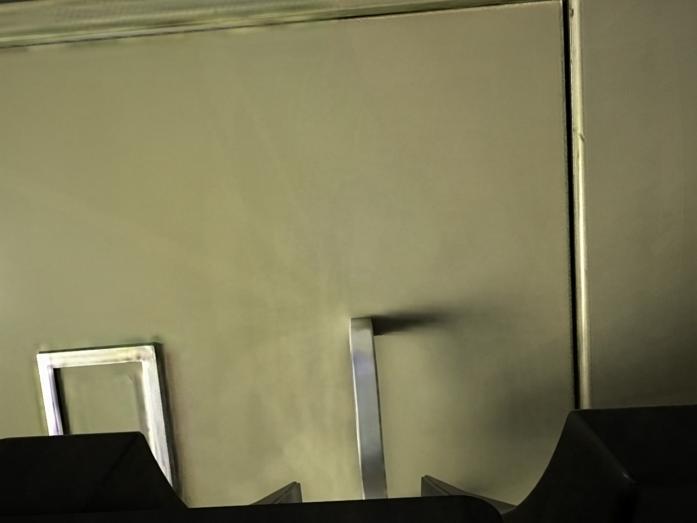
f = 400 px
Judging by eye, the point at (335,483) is 18 cm from the camera.
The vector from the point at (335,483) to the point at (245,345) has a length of 8 cm.
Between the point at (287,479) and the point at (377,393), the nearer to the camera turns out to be the point at (377,393).
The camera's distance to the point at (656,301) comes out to 17 cm.
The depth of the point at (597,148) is 17 cm.
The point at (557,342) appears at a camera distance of 18 cm.
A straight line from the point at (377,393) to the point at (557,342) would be 9 cm long.
